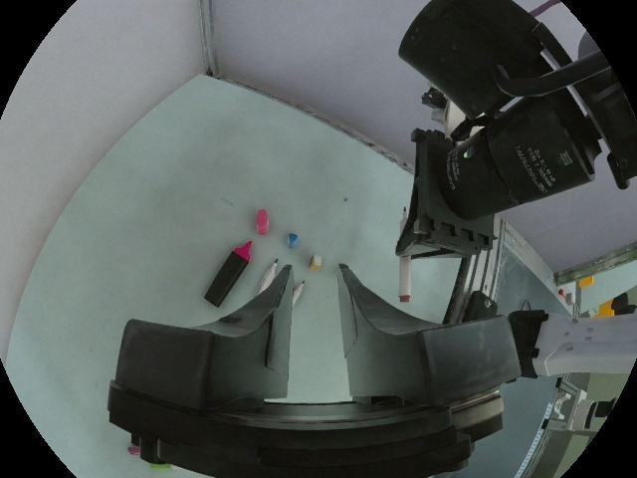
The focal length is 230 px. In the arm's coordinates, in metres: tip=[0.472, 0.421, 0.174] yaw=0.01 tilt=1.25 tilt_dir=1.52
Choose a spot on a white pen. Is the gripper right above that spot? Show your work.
White pen: at (403, 297)
Going straight down, the gripper lands at: (293, 291)
Error right in the image ≈ 0.102 m
Error up in the image ≈ -0.020 m
Image right, in the arm's axes = (cos(yaw), sin(yaw)) = (cos(0.01), sin(0.01)) = (1.000, 0.010)
Image up, in the arm's axes = (-sin(yaw), cos(yaw)) = (-0.010, 1.000)
Move = error right · image right + error up · image up = 0.102 · (1.000, 0.010) + (-0.020) · (-0.010, 1.000) = (0.102, -0.019) m
Target = tip + move = (0.472, 0.421) + (0.102, -0.019) = (0.574, 0.402) m
Distance to move = √(0.102² + (-0.019)²) = 0.104 m
Lined up (within 0.02 m)? 0.104 ≥ 0.02, so no
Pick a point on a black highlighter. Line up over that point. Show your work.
Black highlighter: at (232, 261)
Going straight down, the gripper lands at: (293, 291)
Error right in the image ≈ -0.083 m
Error up in the image ≈ 0.034 m
Image right, in the arm's axes = (cos(yaw), sin(yaw)) = (cos(0.01), sin(0.01)) = (1.000, 0.010)
Image up, in the arm's axes = (-sin(yaw), cos(yaw)) = (-0.010, 1.000)
Move = error right · image right + error up · image up = -0.083 · (1.000, 0.010) + 0.034 · (-0.010, 1.000) = (-0.083, 0.033) m
Target = tip + move = (0.472, 0.421) + (-0.083, 0.033) = (0.389, 0.454) m
Distance to move = √((-0.083)² + 0.033²) = 0.089 m
Already lined up (within 0.02 m)? 0.089 ≥ 0.02, so no
